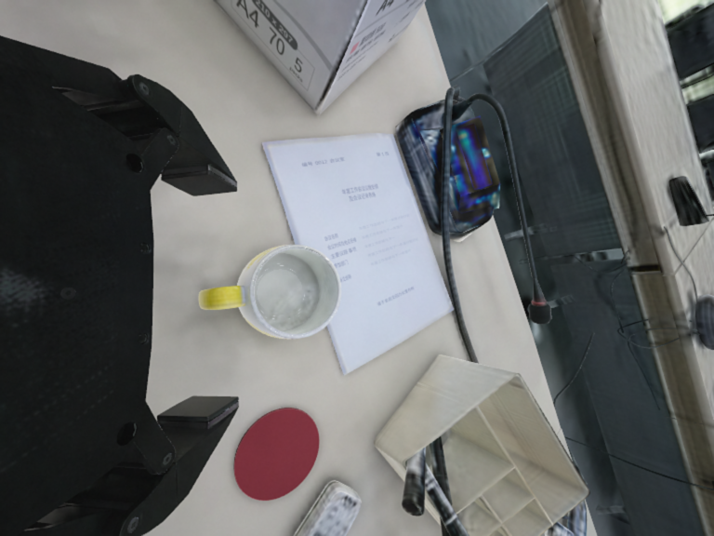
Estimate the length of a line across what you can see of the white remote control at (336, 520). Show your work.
Actual size ≈ 4.9 cm
Opposite edges: (312, 505), (349, 529)
Size in pixels = √((349 − 312)² + (529 − 505)²) = 44 px
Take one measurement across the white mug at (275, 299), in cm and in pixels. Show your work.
Actual size ≈ 8.3 cm
Opposite edges: (251, 260), (300, 338)
Size in pixels = √((300 − 251)² + (338 − 260)²) = 92 px
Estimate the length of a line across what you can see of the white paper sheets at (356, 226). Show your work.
Actual size ≈ 30.1 cm
Opposite edges: (326, 137), (397, 344)
Size in pixels = √((397 − 326)² + (344 − 137)²) = 219 px
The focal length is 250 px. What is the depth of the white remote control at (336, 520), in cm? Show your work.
Distance from the camera = focal length × actual size / size in pixels = 250 × 4.9 / 44 = 27.8 cm
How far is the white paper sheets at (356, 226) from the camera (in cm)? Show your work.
Distance from the camera = focal length × actual size / size in pixels = 250 × 30.1 / 219 = 34.4 cm
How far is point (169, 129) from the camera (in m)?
0.10
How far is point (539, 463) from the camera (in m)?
0.39
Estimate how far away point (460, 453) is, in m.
0.36
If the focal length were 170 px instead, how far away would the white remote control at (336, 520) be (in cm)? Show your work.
Distance from the camera = focal length × actual size / size in pixels = 170 × 4.9 / 44 = 18.9 cm
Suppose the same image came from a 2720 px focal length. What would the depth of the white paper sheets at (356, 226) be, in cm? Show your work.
Distance from the camera = focal length × actual size / size in pixels = 2720 × 30.1 / 219 = 373.8 cm
